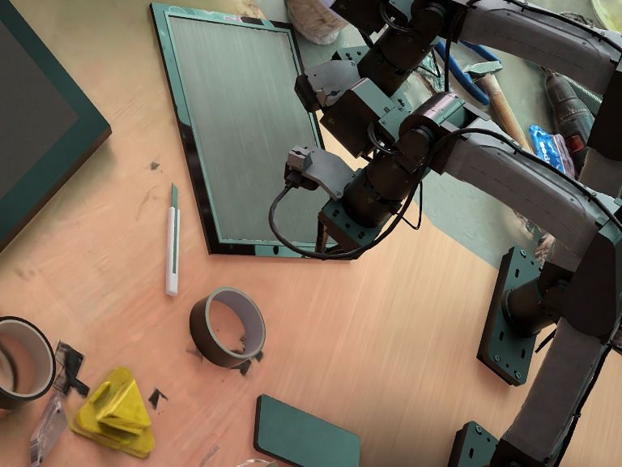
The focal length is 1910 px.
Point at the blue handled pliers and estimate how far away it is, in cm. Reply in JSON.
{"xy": [459, 79], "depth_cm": 265.7}
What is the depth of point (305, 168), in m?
2.15
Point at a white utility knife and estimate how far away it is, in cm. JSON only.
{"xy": [171, 254], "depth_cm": 213.4}
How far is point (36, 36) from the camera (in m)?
2.11
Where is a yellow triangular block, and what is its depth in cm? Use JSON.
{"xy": [107, 417], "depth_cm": 197.3}
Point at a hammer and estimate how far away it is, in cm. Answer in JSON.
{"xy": [498, 96], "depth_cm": 268.5}
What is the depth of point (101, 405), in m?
1.98
